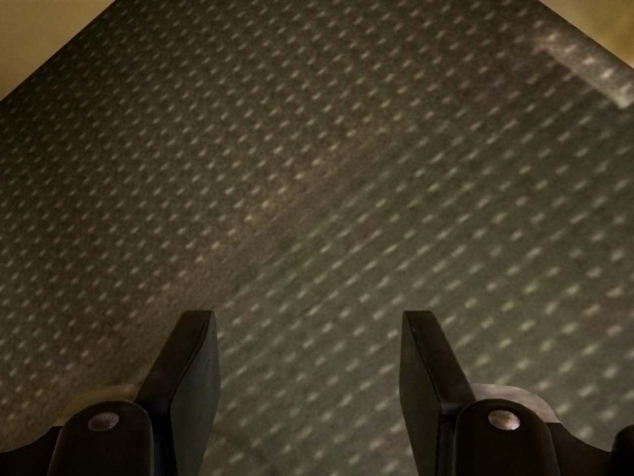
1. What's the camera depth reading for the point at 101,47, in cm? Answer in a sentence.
The distance from the camera to the point at 101,47 is 87.0 cm.
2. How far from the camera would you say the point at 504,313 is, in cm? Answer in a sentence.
The point at 504,313 is at a depth of 53.8 cm.
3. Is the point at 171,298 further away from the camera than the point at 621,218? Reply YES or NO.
YES
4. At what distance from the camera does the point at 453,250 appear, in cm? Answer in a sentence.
The camera sees the point at 453,250 at a depth of 57.5 cm.
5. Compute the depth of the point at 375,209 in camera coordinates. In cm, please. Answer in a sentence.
The range from the camera to the point at 375,209 is 62.0 cm.
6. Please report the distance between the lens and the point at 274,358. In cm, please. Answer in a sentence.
The distance from the camera to the point at 274,358 is 60.4 cm.
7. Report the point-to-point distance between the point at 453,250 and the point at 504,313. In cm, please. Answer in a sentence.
The straight-line distance between the point at 453,250 and the point at 504,313 is 8.2 cm.
